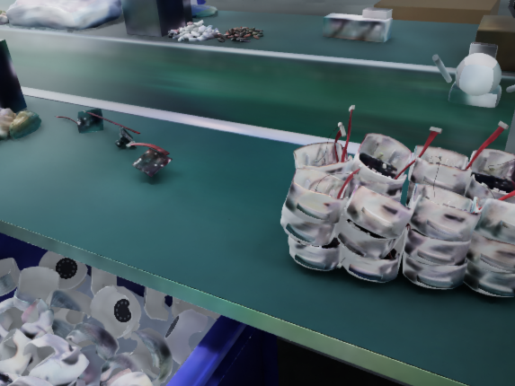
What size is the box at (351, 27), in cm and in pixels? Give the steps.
True size: about 20.1 cm
Edges: (322, 24), (391, 31)
Size in the image = sqrt((391 - 322)^2 + (31 - 24)^2) = 69 px
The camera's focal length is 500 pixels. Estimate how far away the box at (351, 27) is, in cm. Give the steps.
Depth = focal length * true size / size in the image = 500 * 20.1 / 69 = 145.7 cm
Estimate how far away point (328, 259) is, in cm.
60.2
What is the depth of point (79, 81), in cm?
130.9
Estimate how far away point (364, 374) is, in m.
1.40
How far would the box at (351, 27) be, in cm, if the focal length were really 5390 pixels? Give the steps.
Depth = focal length * true size / size in the image = 5390 * 20.1 / 69 = 1570.1 cm
